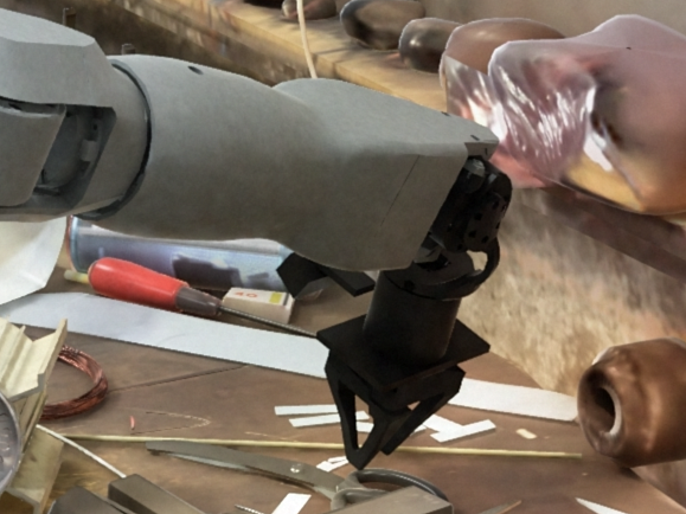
How far apart, point to point, are the long white strip at column 89, row 316 and point column 26, row 229, in cm?
=> 13
Please report the distance between the lens and the long white strip at column 89, row 316. Use cm.
=> 278
What distance is point column 164, row 267 from the camera at, in cm?
=> 283
